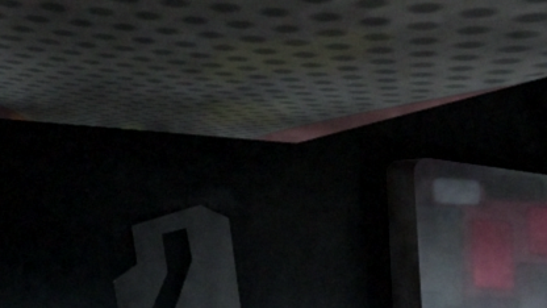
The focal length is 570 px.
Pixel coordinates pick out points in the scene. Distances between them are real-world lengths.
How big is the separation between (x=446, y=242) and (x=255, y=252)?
0.041 m

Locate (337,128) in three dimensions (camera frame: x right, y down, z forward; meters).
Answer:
(0.009, -0.005, 0.096)

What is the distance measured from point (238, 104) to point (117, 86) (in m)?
0.017

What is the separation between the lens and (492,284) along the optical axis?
0.139m

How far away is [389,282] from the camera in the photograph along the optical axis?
5.85 inches

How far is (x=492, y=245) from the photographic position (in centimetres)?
13.9

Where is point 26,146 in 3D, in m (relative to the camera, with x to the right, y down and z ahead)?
(-0.058, -0.001, 0.128)

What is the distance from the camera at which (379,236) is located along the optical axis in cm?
14.9

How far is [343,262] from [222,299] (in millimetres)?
30

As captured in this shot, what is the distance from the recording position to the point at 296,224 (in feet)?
0.471

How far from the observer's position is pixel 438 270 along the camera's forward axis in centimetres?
13.6

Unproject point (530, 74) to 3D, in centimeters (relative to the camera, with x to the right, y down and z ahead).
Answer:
(2.1, -0.7, 5.4)

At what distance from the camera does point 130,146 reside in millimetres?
134

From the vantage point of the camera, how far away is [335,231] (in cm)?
14.6

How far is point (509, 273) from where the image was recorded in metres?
0.140

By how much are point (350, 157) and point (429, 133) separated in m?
0.021
